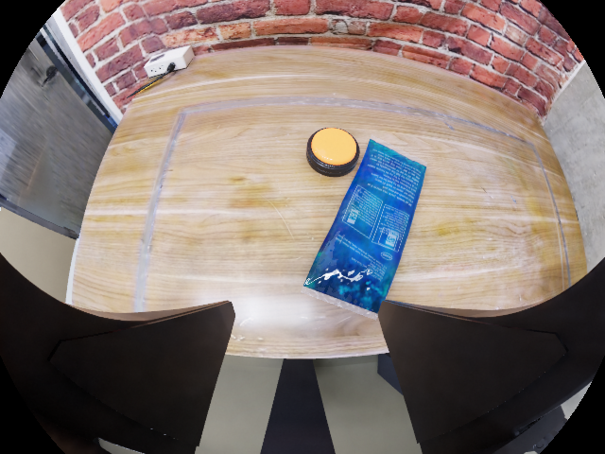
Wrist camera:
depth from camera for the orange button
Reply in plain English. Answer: The orange button appears at a camera distance of 0.332 m.
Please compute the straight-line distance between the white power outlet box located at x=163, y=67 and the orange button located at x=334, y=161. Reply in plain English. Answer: From the white power outlet box located at x=163, y=67 to the orange button located at x=334, y=161 it is 0.580 m.
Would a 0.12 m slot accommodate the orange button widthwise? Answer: yes
